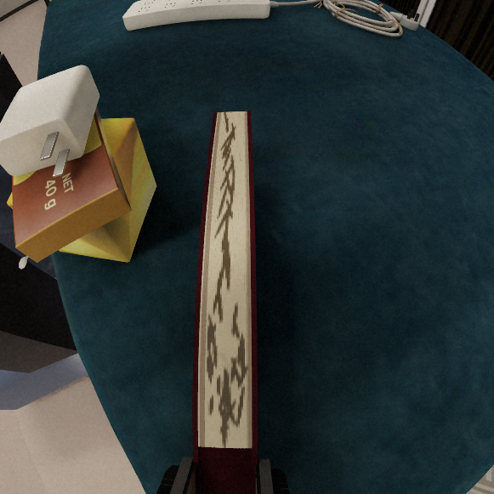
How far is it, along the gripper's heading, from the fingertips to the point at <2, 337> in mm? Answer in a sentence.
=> Only counting the approach direction, the point at <2, 337> is forward of the fingertip plane by 172 millimetres.
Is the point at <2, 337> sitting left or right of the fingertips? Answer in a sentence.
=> In this image, the point at <2, 337> sits on the gripper's left.
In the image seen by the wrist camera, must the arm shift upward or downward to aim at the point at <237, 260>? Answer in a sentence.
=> In the wrist camera image, pointing straight at the point at <237, 260> requires the gripper to move up.
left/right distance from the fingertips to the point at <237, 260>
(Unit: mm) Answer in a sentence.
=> The left-right offset of the point at <237, 260> with respect to the end effector is 5 millimetres right.
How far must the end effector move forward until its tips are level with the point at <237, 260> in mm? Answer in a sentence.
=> Moving straight along its axis, the tool tip reaches the level of the point at <237, 260> after 33 millimetres.
